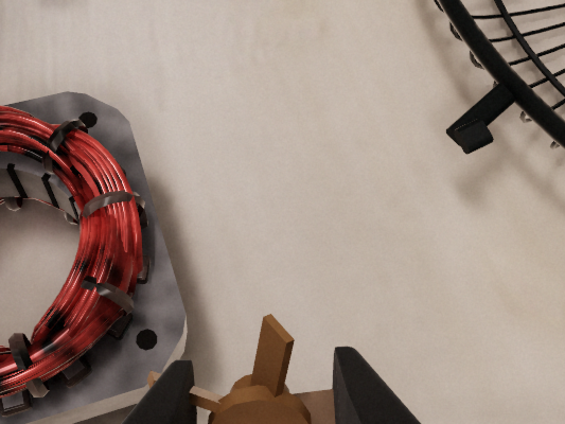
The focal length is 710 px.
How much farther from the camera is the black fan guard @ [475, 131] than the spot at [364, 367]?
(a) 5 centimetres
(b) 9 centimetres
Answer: (b) 9 centimetres
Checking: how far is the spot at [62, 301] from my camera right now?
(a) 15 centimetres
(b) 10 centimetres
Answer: (a) 15 centimetres
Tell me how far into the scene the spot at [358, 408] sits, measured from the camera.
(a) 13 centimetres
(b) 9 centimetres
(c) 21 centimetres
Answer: (b) 9 centimetres
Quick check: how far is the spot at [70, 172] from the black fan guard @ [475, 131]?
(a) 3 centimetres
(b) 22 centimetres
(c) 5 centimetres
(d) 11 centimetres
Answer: (d) 11 centimetres
